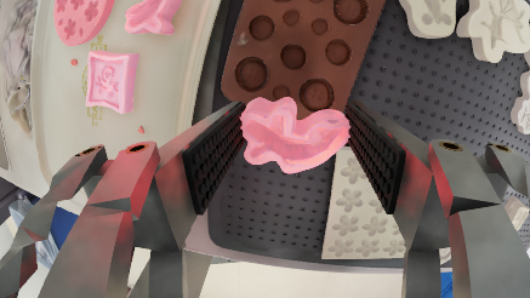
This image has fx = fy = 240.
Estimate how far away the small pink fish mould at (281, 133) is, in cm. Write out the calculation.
True size ≈ 5.1 cm
Endpoints: (242, 123), (340, 148)
Size in the image = √((340 - 242)² + (148 - 123)²) = 101 px
Distance from the camera = focal length · true size / size in the image = 240 · 5.1 / 101 = 12.1 cm
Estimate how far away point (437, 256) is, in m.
0.052
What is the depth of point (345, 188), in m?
0.229
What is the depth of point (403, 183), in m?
0.060
